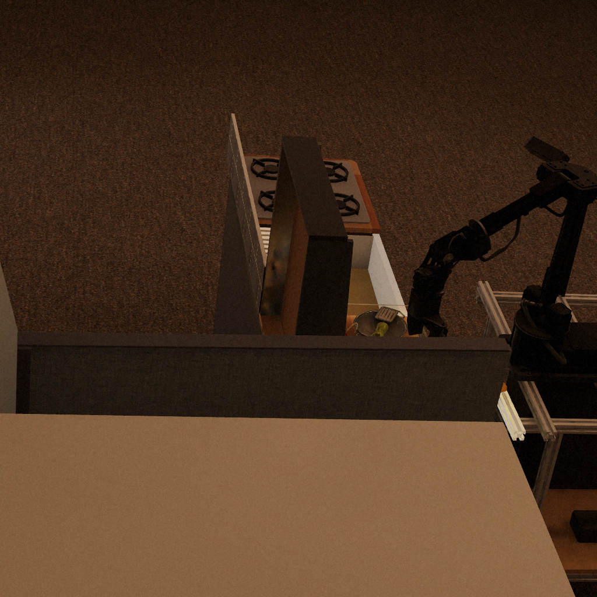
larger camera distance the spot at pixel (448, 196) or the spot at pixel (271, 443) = the spot at pixel (448, 196)
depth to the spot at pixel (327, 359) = 2.2 m
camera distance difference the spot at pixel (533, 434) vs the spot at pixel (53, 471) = 0.9 m
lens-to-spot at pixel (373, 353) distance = 2.2 m
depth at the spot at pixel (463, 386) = 2.2 m
